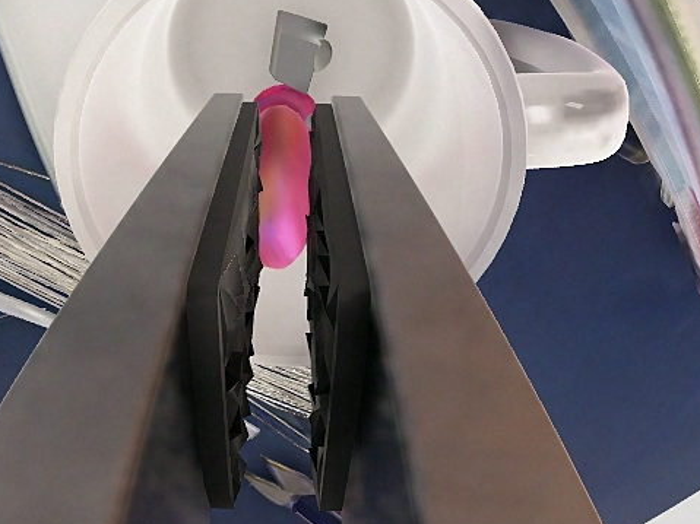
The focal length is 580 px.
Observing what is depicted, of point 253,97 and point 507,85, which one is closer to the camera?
point 507,85

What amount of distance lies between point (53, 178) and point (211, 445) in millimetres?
185

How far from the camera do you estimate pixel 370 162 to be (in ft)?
0.170

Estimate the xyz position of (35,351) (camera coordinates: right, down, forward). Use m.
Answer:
(-0.016, 0.005, 0.026)

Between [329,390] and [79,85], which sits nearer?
[329,390]

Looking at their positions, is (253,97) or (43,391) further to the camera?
(253,97)

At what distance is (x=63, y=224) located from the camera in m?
0.206

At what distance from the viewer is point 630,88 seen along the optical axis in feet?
0.545

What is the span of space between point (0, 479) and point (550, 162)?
99 mm

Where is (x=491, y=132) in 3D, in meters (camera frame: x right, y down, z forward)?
(0.024, -0.021, 0.092)

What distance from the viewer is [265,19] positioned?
0.171 m

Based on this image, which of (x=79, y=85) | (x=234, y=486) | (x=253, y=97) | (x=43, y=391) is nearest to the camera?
(x=43, y=391)

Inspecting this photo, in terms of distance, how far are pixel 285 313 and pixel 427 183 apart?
0.136 ft

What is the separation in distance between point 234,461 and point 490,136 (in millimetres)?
69

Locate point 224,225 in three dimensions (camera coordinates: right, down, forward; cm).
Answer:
(-0.9, -0.3, 4.1)

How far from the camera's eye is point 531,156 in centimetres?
9.8

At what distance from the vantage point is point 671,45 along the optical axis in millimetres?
115

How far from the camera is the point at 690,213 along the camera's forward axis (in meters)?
0.195

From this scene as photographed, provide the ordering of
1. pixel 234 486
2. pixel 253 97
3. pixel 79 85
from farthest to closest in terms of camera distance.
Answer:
pixel 253 97 → pixel 79 85 → pixel 234 486

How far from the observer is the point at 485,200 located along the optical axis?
9.5cm

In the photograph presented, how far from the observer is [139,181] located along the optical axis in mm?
109
